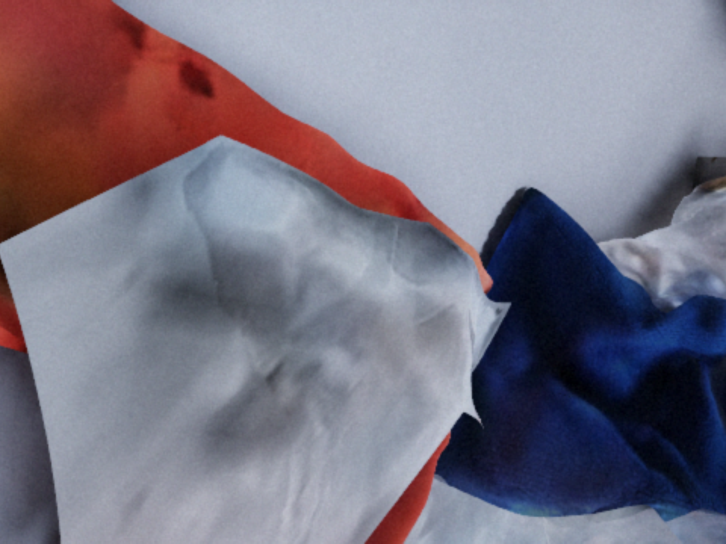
The point at x=207, y=103 or the tissue located at x=256, y=277: which one is farther away from the camera? point at x=207, y=103
What distance separates the point at x=35, y=405 from the tissue located at x=256, y=277 in inches? Digits only. 2.5
What's the distance from my viewpoint to the point at x=161, y=52 in inches? Digits only. 8.1
For this image, determine the depth of the point at x=288, y=435. (Unit: inches) Digits only. 7.5
Of the point at x=35, y=405 and the point at x=487, y=248, is the latter farther from the camera? yes
What distance is the point at x=253, y=275 from the camera at in inches? Digits only. 7.2
